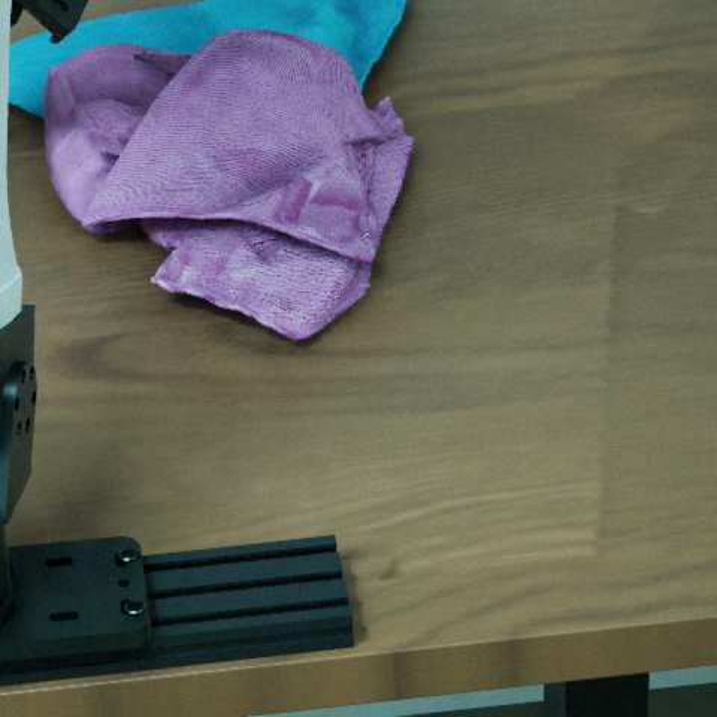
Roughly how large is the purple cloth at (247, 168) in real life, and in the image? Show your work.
Actual size ≈ 14.8 cm
Opposite edges: (149, 107), (376, 249)
Size in pixels = √((376 − 149)² + (249 − 107)²) = 268 px
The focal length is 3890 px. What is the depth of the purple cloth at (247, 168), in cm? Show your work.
Depth = focal length × actual size ÷ size in pixels = 3890 × 14.8 ÷ 268 = 214.8 cm
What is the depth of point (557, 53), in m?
2.195
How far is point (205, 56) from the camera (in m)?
2.084
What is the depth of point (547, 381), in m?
1.938
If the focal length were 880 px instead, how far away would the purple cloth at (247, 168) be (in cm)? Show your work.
Depth = focal length × actual size ÷ size in pixels = 880 × 14.8 ÷ 268 = 48.6 cm
